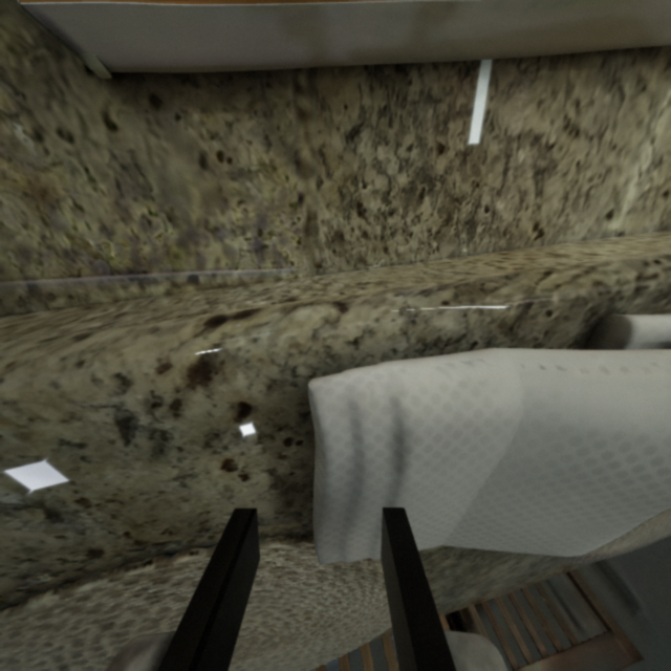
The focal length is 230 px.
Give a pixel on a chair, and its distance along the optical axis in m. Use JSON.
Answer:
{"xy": [613, 645], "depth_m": 0.600}

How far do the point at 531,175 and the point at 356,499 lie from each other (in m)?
0.269

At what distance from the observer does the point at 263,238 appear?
173 mm

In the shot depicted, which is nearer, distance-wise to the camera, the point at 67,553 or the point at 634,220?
the point at 67,553

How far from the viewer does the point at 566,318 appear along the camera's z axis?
108 mm

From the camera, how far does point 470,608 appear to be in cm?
69.2

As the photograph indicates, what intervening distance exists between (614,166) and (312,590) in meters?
0.439

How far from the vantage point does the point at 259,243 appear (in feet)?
0.571

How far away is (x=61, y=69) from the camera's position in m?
0.120

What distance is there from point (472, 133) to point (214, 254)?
0.210m

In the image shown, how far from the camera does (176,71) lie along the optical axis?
0.417ft

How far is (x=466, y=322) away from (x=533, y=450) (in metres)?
0.052

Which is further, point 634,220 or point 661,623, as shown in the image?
point 661,623

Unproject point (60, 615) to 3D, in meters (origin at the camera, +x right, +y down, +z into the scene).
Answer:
(-0.158, 0.161, 0.132)

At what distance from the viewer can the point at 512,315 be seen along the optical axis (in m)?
0.102

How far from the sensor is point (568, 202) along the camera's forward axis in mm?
207

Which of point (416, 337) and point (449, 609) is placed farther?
point (449, 609)

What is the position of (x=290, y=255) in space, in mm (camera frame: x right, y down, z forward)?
(-35, -64, 182)
